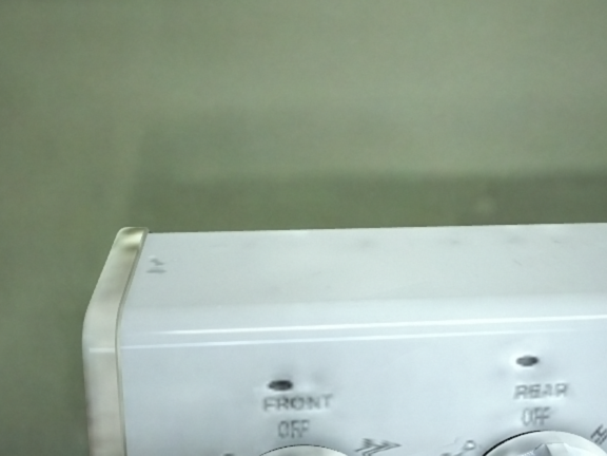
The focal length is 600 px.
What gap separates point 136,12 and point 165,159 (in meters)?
0.065

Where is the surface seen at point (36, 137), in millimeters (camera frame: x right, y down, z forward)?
(-119, -40, 273)

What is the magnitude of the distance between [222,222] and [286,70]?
0.081 meters

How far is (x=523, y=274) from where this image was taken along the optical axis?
18.7 cm

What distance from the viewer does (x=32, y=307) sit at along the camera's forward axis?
315 mm

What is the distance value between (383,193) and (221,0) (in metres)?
0.116

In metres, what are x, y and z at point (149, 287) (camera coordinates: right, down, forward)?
(-0.046, 0.018, 0.180)

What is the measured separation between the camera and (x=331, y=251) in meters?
0.198

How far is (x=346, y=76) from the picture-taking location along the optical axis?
0.268m

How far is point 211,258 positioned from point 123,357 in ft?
0.138

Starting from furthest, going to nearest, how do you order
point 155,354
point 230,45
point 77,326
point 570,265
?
point 77,326, point 230,45, point 570,265, point 155,354

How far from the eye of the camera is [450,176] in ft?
0.967

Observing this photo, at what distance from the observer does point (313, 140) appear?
0.282 meters

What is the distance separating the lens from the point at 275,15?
0.254 meters

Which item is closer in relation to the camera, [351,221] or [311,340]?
[311,340]

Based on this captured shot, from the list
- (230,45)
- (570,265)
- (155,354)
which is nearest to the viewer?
(155,354)

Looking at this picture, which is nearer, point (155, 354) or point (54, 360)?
point (155, 354)

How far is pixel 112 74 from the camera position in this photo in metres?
0.262

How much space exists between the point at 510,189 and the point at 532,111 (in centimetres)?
4.1

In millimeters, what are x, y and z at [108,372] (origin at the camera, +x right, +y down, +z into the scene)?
(-53, 39, 165)

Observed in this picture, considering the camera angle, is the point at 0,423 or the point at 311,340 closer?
the point at 311,340

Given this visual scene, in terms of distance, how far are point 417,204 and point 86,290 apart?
174 millimetres

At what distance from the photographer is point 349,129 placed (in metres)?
0.280
